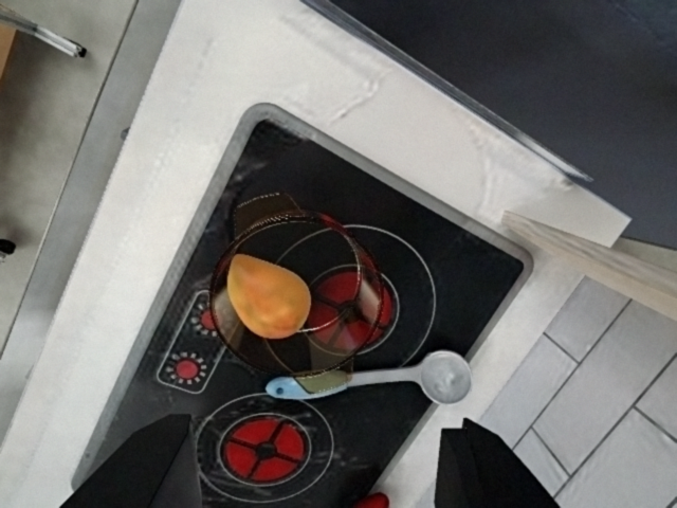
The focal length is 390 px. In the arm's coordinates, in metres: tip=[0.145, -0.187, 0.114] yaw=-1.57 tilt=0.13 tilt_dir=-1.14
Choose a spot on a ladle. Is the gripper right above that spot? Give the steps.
Ladle: pixel (452, 386)
Spot straight below the gripper: (301, 255)
Gap right in the image ≈ 0.096 m
Gap up in the image ≈ -0.092 m
Image right, in the arm's axes = (cos(yaw), sin(yaw)) = (cos(-1.57), sin(-1.57)) = (0.001, -1.000)
Image up, in the arm's axes = (-sin(yaw), cos(yaw)) = (1.000, 0.001)
Move = gap right × image right + gap up × image up = 0.096 × (0.001, -1.000) + (-0.092) × (1.000, 0.001) = (-0.092, -0.096) m
Target = tip + move = (0.145, -0.187) + (-0.092, -0.096) = (0.053, -0.283) m
Distance to move = √((-0.092)² + (-0.096)²) = 0.133 m
Lined up (within 0.02 m)? 0.133 ≥ 0.02, so no
